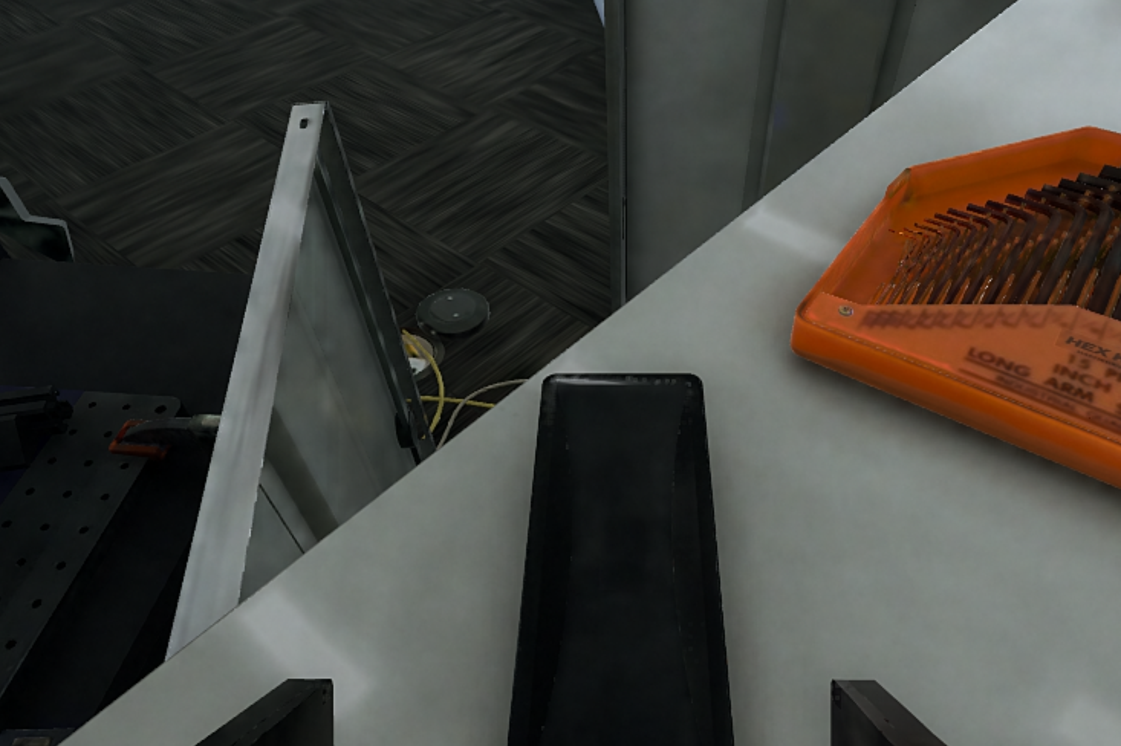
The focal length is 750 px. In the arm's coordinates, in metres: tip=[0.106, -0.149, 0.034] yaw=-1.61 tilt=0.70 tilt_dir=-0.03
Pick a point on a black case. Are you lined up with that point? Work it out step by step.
Black case: pixel (610, 491)
Where the gripper would land if it went straight down: (589, 736)
Error right in the image ≈ 0.004 m
Error up in the image ≈ 0.063 m
Image right, in the arm's axes = (cos(yaw), sin(yaw)) = (cos(-1.61), sin(-1.61)) = (-0.039, -0.999)
Image up, in the arm's axes = (-sin(yaw), cos(yaw)) = (0.999, -0.039)
Move = error right × image right + error up × image up = 0.004 × (-0.039, -0.999) + 0.063 × (0.999, -0.039) = (0.063, -0.006) m
Goal = tip + move = (0.106, -0.149) + (0.063, -0.006) = (0.169, -0.155) m
Length of the move = √(0.063² + (-0.006)²) = 0.063 m
Lined up (within 0.02 m)? 0.063 ≥ 0.02, so no
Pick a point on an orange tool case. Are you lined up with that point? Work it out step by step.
Orange tool case: pixel (1100, 311)
Where the gripper would land if it went straight down: (589, 736)
Error right in the image ≈ 0.172 m
Error up in the image ≈ 0.150 m
Image right, in the arm's axes = (cos(yaw), sin(yaw)) = (cos(-1.61), sin(-1.61)) = (-0.039, -0.999)
Image up, in the arm's axes = (-sin(yaw), cos(yaw)) = (0.999, -0.039)
Move = error right × image right + error up × image up = 0.172 × (-0.039, -0.999) + 0.150 × (0.999, -0.039) = (0.143, -0.178) m
Goal = tip + move = (0.106, -0.149) + (0.143, -0.178) = (0.249, -0.327) m
Length of the move = √(0.143² + (-0.178)²) = 0.228 m
Lined up (within 0.02 m)? 0.228 ≥ 0.02, so no
